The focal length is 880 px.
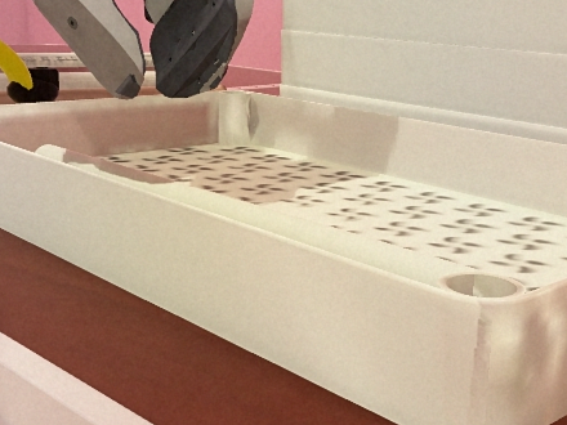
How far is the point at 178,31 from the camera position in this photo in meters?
0.34

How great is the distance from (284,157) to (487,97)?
0.11 meters

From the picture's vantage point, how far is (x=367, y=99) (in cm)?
48.1

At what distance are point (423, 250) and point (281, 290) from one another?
0.10 meters

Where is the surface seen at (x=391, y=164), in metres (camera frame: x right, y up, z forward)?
(0.052, 0.023, 0.420)

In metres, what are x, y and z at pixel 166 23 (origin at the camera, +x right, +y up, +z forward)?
(-0.045, 0.073, 0.340)

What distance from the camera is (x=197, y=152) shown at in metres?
0.47

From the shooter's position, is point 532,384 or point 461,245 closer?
point 532,384

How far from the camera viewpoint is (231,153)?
1.530ft

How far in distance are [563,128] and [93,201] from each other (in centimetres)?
22.3

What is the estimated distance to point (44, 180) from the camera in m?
0.30

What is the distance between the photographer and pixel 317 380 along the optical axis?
208 mm

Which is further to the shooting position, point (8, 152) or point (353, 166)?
point (353, 166)

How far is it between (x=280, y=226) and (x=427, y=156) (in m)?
0.14

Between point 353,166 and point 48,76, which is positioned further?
point 48,76

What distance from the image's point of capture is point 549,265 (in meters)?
0.29

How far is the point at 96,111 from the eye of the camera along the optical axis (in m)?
0.45

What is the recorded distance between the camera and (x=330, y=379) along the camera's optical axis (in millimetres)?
205

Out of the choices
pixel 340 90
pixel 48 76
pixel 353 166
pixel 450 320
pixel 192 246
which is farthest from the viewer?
pixel 48 76

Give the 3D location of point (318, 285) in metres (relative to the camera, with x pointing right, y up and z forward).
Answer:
(0.008, -0.017, 0.202)

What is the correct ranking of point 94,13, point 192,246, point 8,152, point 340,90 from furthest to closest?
1. point 340,90
2. point 8,152
3. point 94,13
4. point 192,246

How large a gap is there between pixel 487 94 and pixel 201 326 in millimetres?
234

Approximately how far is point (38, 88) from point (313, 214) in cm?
27.5
